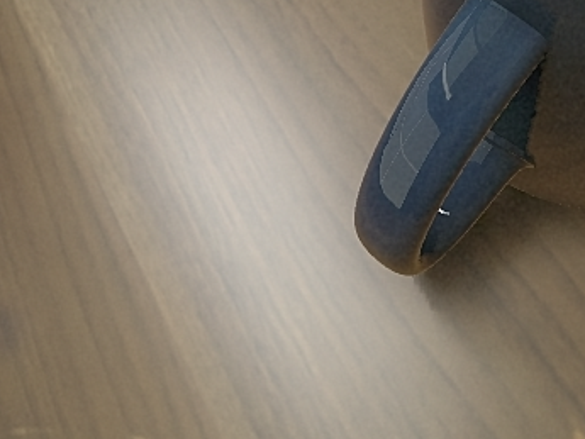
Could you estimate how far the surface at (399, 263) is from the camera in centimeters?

16.0

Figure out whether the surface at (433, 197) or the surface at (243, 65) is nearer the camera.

surface at (433, 197)

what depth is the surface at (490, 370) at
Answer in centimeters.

19.3

